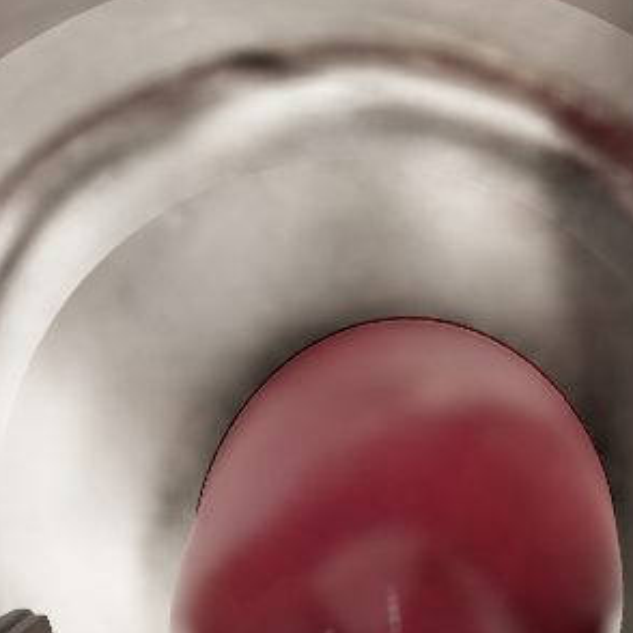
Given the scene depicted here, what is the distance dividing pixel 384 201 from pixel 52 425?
3.8 cm

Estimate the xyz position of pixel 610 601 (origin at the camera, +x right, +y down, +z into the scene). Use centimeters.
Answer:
(2.3, 2.2, 10.6)

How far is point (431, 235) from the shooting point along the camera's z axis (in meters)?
0.130

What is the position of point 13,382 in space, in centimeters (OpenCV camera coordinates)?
(-2.9, 0.6, 13.5)

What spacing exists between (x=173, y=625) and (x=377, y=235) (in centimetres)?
4.2

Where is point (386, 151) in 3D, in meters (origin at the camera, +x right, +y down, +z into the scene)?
(0.007, -0.015, 0.129)

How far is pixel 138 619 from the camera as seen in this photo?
0.136 metres

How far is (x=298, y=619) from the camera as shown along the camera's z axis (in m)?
0.092

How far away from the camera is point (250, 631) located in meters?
0.095

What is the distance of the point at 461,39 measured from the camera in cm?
12.3

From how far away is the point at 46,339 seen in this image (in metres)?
0.134

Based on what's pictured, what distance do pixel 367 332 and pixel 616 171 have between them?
27 mm

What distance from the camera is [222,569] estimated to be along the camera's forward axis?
10.1cm

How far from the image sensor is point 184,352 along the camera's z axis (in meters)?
0.133

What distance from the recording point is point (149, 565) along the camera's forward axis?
135mm

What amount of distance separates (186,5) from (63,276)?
1.17 inches
